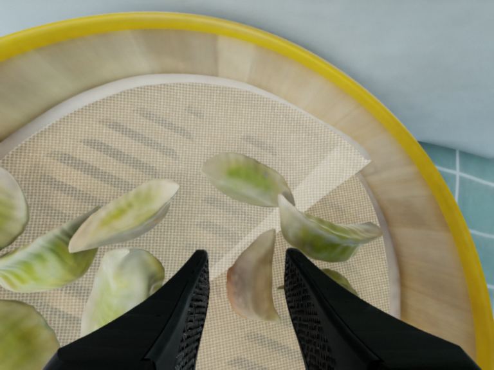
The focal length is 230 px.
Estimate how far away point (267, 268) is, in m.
0.118
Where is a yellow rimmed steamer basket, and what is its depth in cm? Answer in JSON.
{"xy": [48, 72], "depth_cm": 10.2}
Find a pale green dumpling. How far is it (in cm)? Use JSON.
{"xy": [127, 221], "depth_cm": 10.2}
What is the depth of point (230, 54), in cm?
10.8
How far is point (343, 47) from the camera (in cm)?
10.3
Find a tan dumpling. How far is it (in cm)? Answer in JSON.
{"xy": [242, 284], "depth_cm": 10.9}
